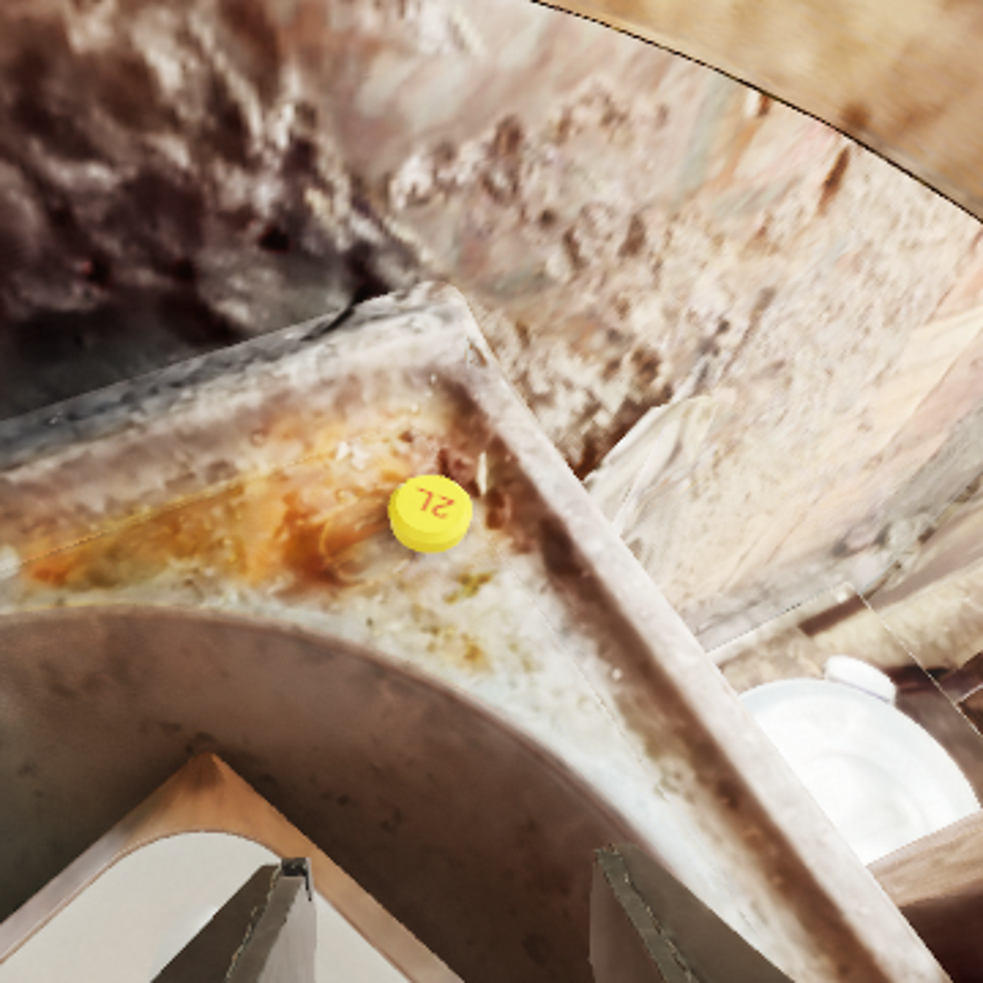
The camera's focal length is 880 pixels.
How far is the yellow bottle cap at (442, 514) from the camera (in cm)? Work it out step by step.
Physical size: about 3.0 cm
Edges: (391, 514), (472, 514)
Size in pixels = 472 - 391 = 81 px
Depth = focal length * physical size / size in pixels = 880 * 3.0 / 81 = 32.6 cm
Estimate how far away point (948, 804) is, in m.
1.022
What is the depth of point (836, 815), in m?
1.117
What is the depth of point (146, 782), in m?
0.386
